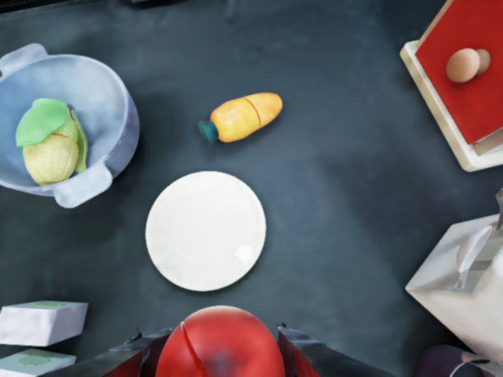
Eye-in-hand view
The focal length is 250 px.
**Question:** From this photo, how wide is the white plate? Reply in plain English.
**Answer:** To grasp the white plate, the gripper must open about 9.8 cm.

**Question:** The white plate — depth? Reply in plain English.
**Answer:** The camera sees the white plate at a depth of 21.1 cm.

